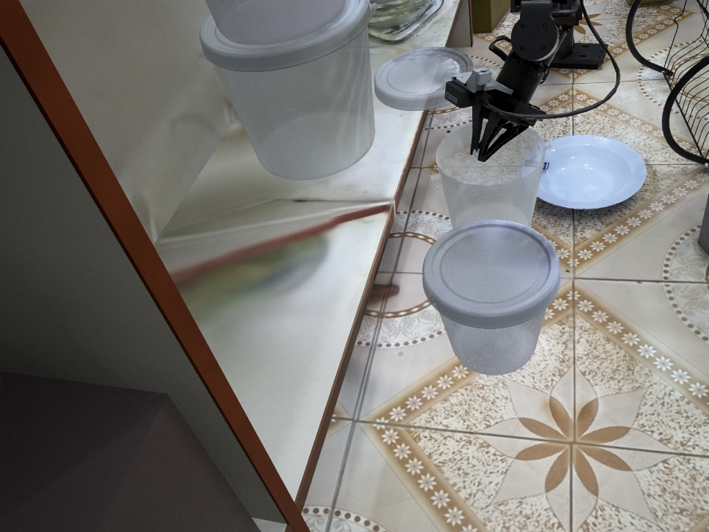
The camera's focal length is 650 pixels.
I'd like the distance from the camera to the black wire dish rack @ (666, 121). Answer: about 1037 millimeters
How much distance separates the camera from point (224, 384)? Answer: about 479 millimeters
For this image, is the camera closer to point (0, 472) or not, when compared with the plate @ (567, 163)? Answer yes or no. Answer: yes
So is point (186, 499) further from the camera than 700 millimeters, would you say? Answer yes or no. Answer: no
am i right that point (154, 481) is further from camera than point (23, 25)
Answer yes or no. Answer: yes
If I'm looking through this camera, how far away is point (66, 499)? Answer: about 402 millimeters
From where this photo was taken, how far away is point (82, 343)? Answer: about 458 millimeters
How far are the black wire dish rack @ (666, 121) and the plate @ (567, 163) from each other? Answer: about 176 millimeters
